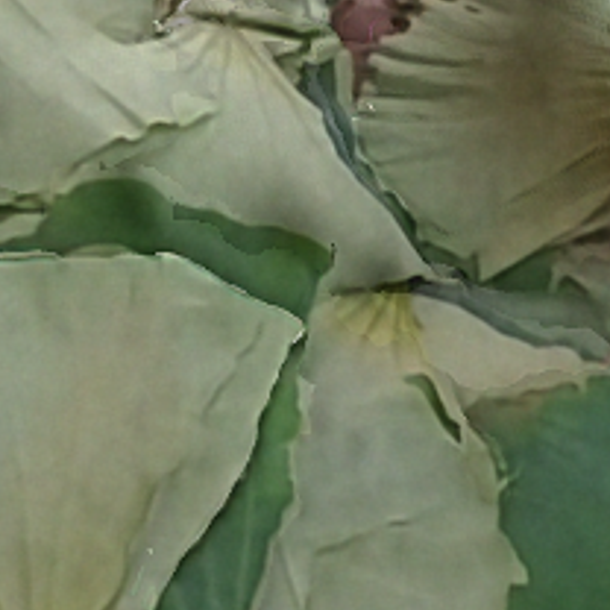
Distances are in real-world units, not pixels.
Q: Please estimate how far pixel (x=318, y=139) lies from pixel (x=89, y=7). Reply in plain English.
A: It's about 0.204 metres.
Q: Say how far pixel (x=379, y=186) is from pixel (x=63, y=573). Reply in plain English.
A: About 0.518 metres, straight-line.
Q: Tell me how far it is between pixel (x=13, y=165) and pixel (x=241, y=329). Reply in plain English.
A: Roughly 0.209 metres.
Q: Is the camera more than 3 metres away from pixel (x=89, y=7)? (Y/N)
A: N
